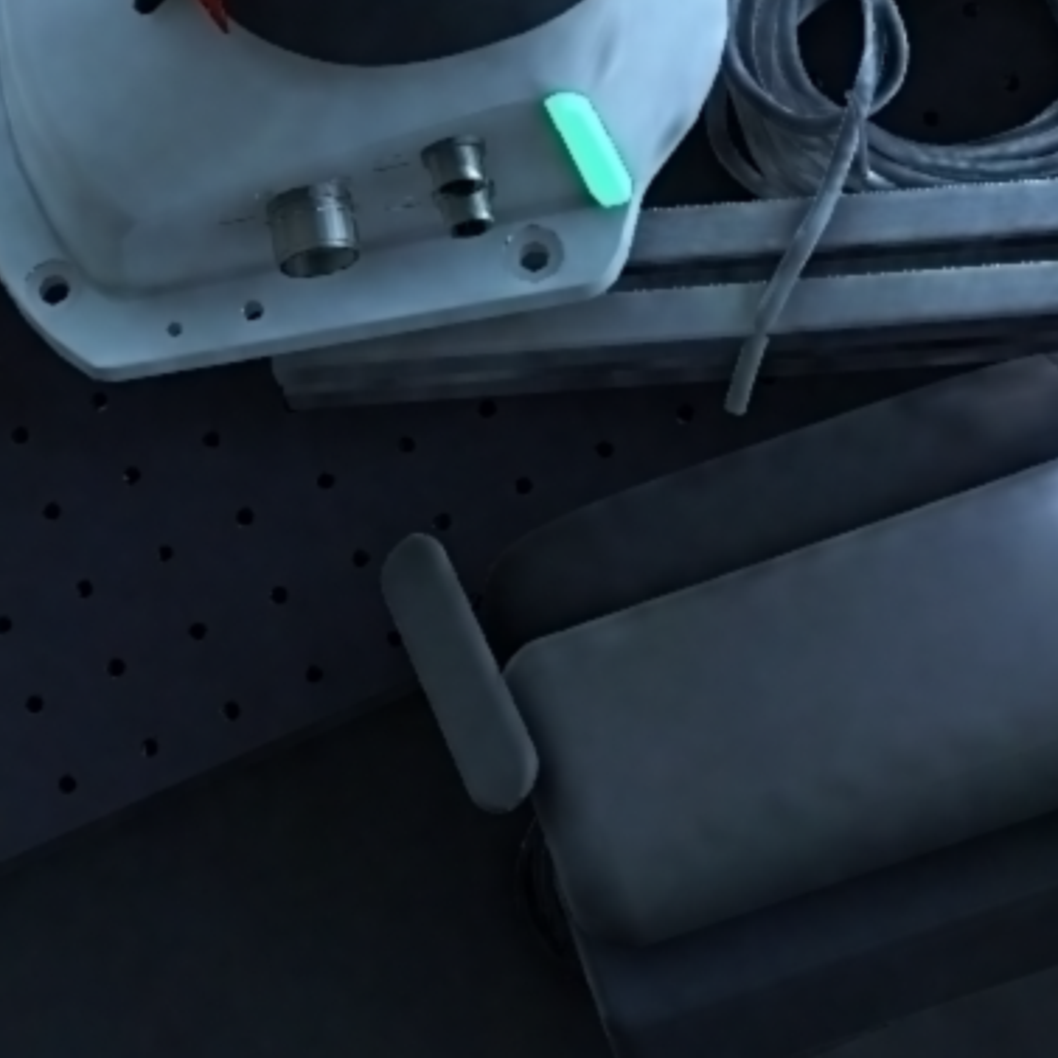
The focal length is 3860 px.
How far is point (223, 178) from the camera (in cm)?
101.0
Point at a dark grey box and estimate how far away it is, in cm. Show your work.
Position in the image: (775, 818)
Edge pixels: (737, 452), (903, 1018)
Size in the image = √((903 - 737)² + (1018 - 452)²) = 590 px
True size ≈ 15.3 cm
Depth = focal length · true size / size in the image = 3860 · 15.3 / 590 = 100.1 cm
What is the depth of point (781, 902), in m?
0.988
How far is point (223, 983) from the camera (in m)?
1.078
